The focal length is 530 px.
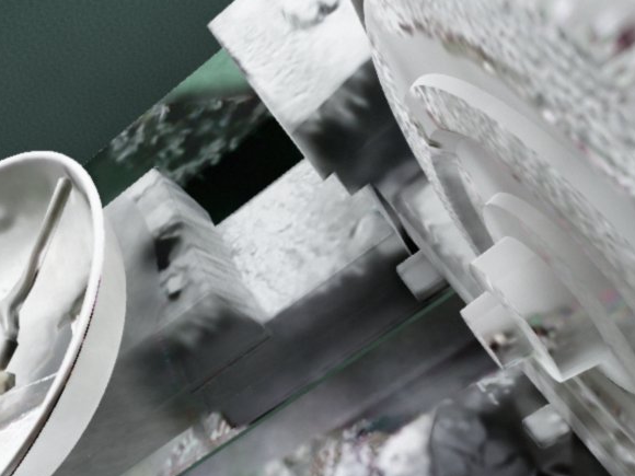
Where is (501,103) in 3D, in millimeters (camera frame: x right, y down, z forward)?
(21, -15, 65)

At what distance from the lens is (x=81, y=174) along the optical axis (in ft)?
1.199

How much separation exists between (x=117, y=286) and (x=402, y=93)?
0.290 m

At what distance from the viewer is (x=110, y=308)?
32.9 centimetres

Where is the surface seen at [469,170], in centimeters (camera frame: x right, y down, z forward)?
(2.7, -1.2, 10.3)

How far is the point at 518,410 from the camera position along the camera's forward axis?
1.074 m

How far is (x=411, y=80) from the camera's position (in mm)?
95

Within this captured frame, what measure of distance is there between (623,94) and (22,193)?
50.0 cm

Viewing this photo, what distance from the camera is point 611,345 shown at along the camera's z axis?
0.082 metres

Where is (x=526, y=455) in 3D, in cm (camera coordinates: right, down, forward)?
(38.0, 40.9, 102.1)

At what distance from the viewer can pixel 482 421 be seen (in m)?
1.092

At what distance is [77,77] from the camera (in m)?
1.045

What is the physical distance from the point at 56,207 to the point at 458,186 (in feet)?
1.220

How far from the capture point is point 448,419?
43.87 inches

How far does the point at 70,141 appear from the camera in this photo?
1125 mm
